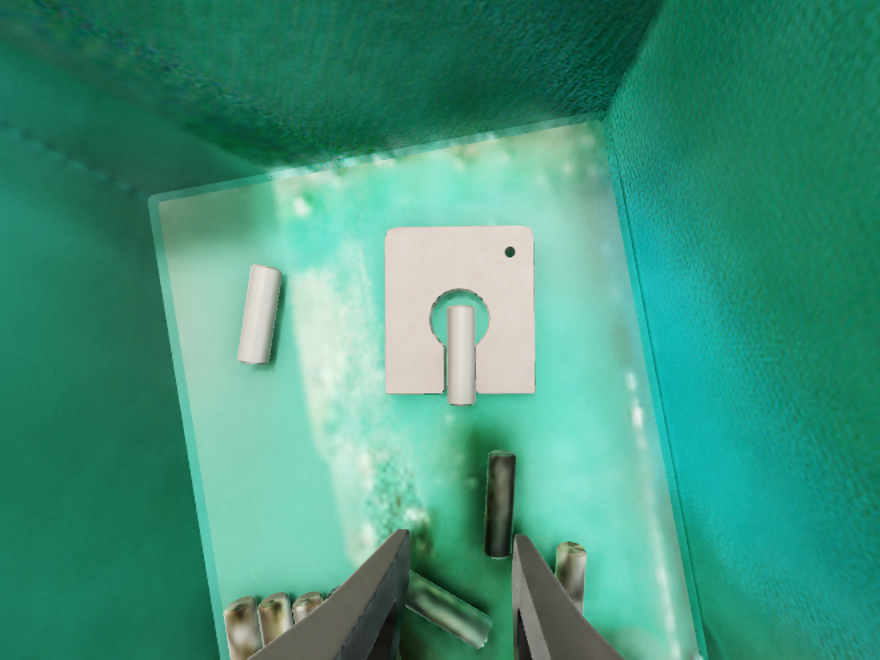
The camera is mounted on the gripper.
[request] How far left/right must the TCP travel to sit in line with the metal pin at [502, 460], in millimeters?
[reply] 11 mm right.
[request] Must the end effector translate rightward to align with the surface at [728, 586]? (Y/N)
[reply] Y.
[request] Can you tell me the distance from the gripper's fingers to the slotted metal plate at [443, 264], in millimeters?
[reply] 85 mm.
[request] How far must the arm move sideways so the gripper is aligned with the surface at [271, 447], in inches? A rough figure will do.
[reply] 3 in left.
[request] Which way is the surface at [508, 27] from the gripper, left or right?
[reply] Right.
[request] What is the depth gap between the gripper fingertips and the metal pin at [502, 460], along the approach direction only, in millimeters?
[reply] 33 mm.
